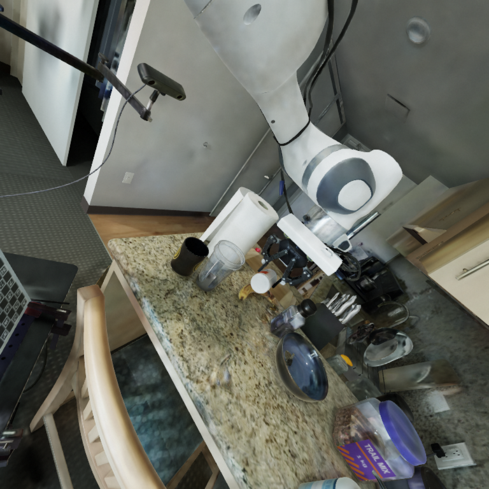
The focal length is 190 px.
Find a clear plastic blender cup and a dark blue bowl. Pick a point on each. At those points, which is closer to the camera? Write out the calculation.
Clear plastic blender cup: pixel (218, 264), depth ≈ 53.8 cm
Dark blue bowl: pixel (306, 359), depth ≈ 64.1 cm
Comparison: 53.8 < 64.1
Closer to the camera: clear plastic blender cup
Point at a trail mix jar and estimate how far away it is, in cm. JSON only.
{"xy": [363, 455], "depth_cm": 46.9}
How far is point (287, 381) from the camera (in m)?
0.508
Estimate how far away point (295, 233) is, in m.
0.348
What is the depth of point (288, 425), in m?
0.474
